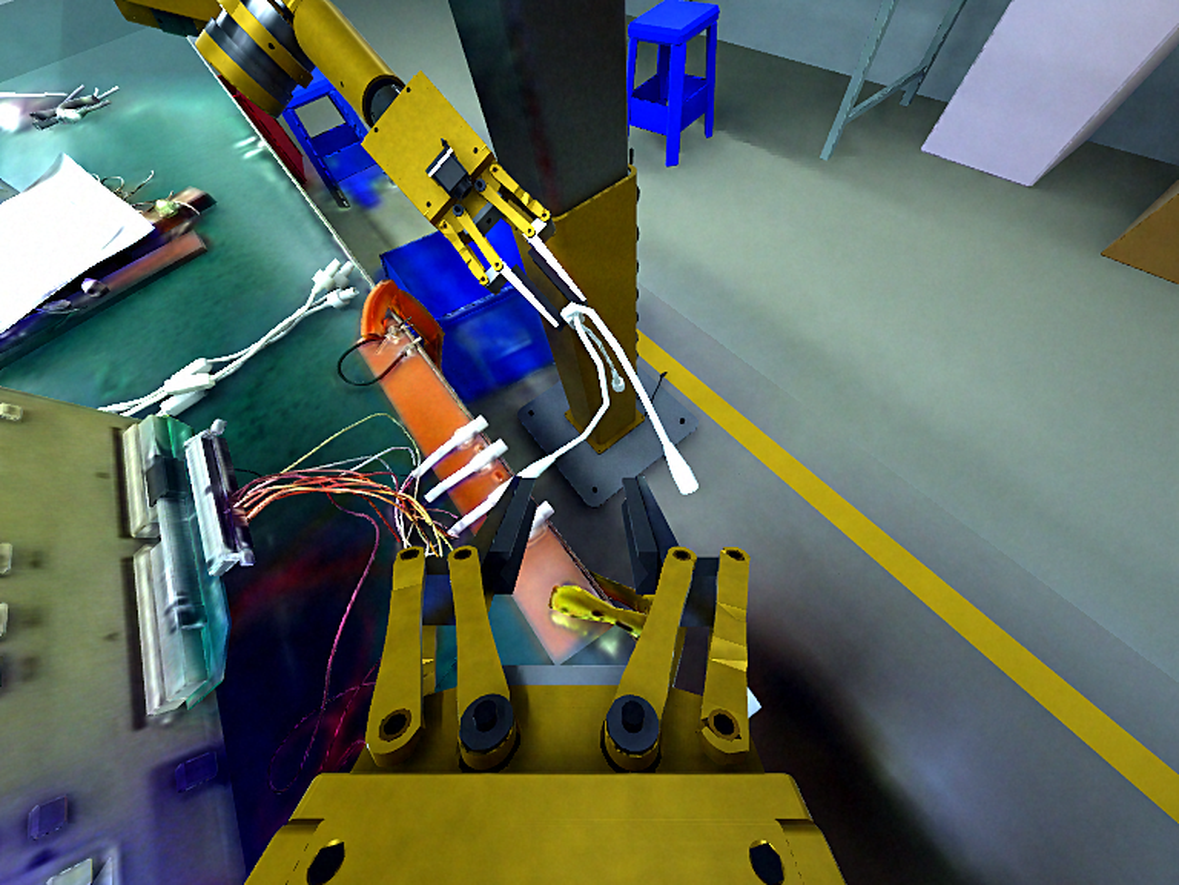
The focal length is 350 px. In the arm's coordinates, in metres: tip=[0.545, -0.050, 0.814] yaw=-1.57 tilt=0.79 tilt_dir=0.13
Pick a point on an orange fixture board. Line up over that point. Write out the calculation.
Orange fixture board: at (409, 372)
Where the gripper would land: (624, 585)
Error right in the picture ≈ -0.207 m
Error up in the picture ≈ 0.173 m
Picture right, in the arm's axes = (cos(yaw), sin(yaw)) = (cos(-1.57), sin(-1.57)) = (0.001, -1.000)
Picture up, in the arm's axes = (-sin(yaw), cos(yaw)) = (1.000, 0.001)
Move = error right · picture right + error up · picture up = -0.207 · (0.001, -1.000) + 0.173 · (1.000, 0.001) = (0.173, 0.207) m
Goal = tip + move = (0.545, -0.050) + (0.173, 0.207) = (0.718, 0.157) m
Length of the move = √(0.173² + 0.207²) = 0.270 m
Lined up before the move (within 0.02 m)? 0.270 ≥ 0.02, so no
